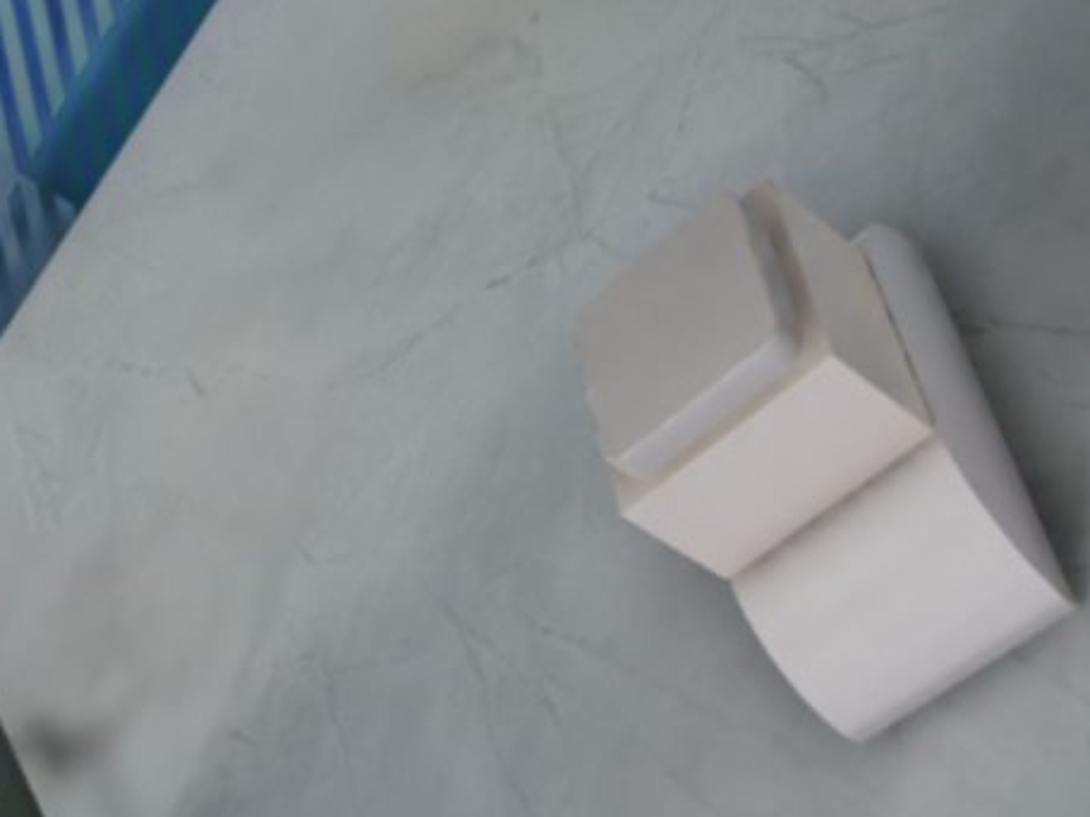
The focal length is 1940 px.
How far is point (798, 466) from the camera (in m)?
0.221
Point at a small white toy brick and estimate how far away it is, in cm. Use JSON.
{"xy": [676, 367], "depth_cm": 21.9}
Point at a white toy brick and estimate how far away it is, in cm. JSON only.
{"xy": [894, 557], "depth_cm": 22.2}
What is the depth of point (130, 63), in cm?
54.6
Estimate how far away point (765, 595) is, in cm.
23.2
